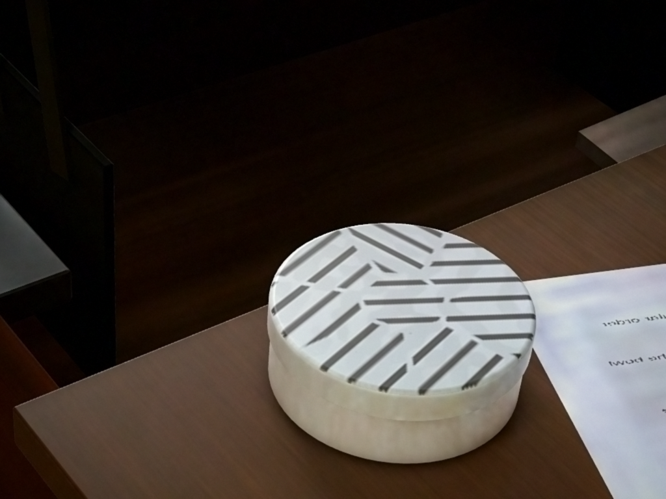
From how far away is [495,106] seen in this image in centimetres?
114.4

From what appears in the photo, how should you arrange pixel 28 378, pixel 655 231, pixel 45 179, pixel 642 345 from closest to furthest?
1. pixel 28 378
2. pixel 642 345
3. pixel 655 231
4. pixel 45 179

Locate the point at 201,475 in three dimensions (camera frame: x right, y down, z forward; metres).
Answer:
(-0.049, 0.084, 0.584)

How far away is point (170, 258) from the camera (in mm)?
974

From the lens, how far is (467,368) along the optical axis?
58.4 cm

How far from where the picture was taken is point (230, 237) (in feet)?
3.267

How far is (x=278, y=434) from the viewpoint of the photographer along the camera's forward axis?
0.604m

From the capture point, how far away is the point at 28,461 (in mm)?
623

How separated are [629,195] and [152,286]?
32.6 cm

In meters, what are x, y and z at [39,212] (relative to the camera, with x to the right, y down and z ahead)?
(-0.161, -0.021, 0.862)

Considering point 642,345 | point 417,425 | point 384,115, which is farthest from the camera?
point 384,115

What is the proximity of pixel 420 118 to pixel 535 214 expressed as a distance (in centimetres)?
40.0

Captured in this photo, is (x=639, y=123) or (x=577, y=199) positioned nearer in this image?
(x=577, y=199)

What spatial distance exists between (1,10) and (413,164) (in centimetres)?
29.4

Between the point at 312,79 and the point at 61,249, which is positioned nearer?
the point at 61,249

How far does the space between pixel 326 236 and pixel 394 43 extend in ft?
1.919

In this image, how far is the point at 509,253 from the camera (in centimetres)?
70.6

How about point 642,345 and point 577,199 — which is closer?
point 642,345

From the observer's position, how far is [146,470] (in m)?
0.584

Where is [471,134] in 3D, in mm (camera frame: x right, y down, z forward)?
(98, -81, 1112)

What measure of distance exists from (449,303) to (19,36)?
1.622ft

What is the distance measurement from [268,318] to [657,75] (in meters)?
0.575

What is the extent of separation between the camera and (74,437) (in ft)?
1.950
